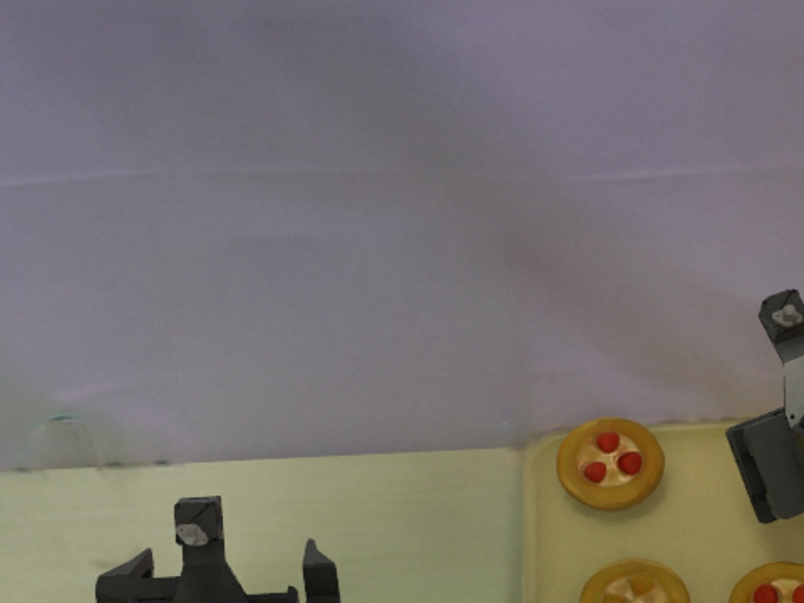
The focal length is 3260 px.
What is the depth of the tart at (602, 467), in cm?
226.6
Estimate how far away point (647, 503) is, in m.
2.221
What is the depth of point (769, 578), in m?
2.147
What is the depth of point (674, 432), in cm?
224.7
